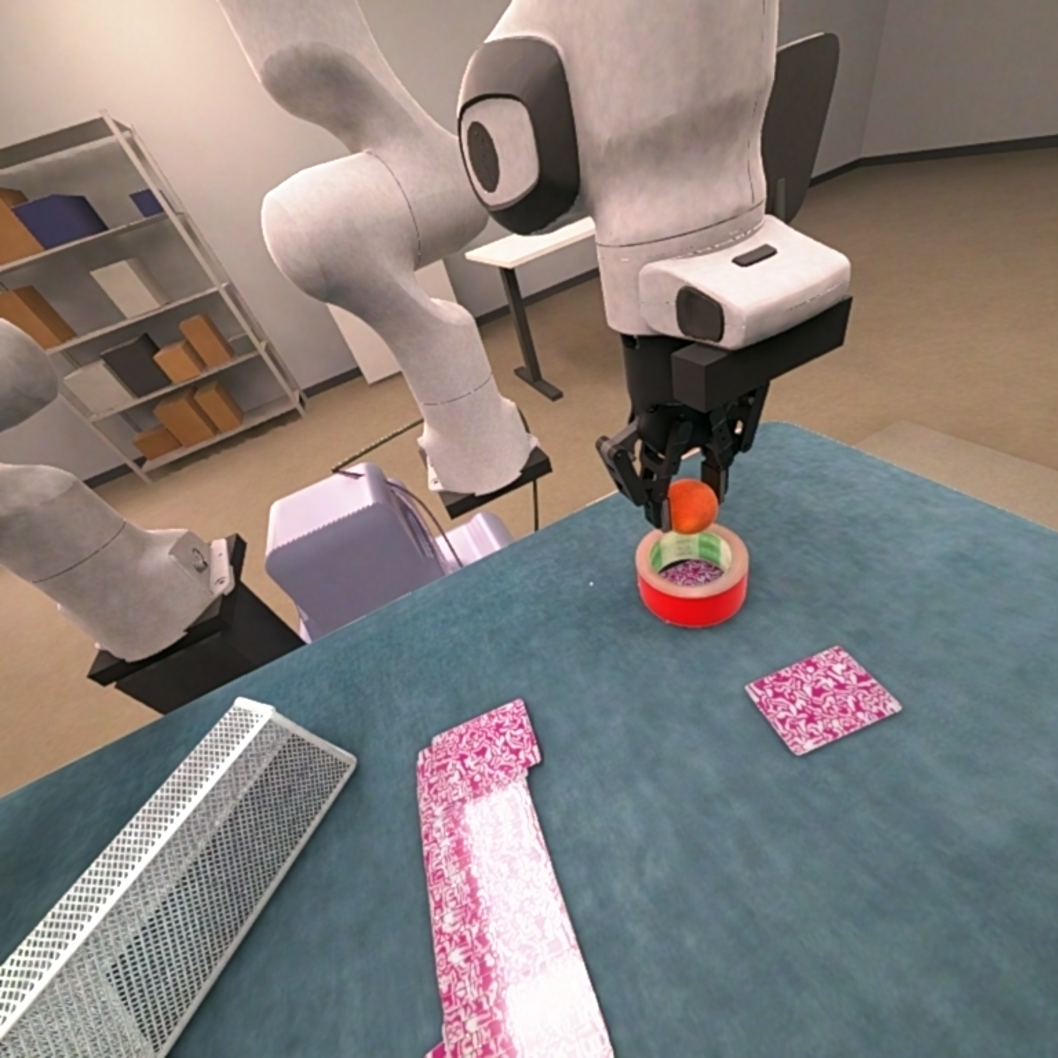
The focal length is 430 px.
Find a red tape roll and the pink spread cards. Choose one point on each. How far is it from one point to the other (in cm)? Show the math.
Red tape roll: pixel (712, 540), depth ≈ 43.3 cm
Pink spread cards: pixel (509, 938), depth ≈ 28.0 cm
Gap across the image ≈ 31.9 cm
Depth gap = 43.3 - 28.0 = 15.3 cm
Distance = sqrt(gap across the image^2 + depth gap^2) = sqrt(31.9^2 + 15.3^2) = 35.4 cm
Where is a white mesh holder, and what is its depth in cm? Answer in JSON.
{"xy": [90, 973], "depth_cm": 24.2}
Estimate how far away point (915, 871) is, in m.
0.257
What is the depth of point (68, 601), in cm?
50.6
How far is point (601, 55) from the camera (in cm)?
18.2
